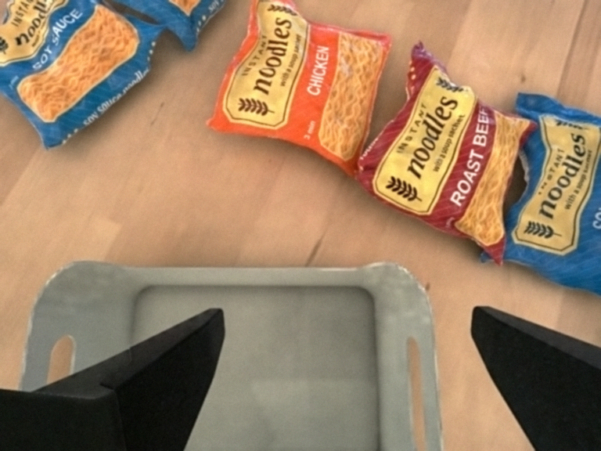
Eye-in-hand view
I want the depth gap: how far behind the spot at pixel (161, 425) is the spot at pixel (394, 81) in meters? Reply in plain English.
Seen from the camera, the spot at pixel (394, 81) lies further off than the spot at pixel (161, 425) by about 0.21 m.
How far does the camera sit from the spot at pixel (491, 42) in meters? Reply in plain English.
Seen from the camera, the spot at pixel (491, 42) lies at a depth of 0.29 m.
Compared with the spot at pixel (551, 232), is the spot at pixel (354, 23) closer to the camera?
No
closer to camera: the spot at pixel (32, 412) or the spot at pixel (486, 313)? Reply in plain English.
The nearer to the camera, of the spot at pixel (32, 412) and the spot at pixel (486, 313), is the spot at pixel (32, 412).
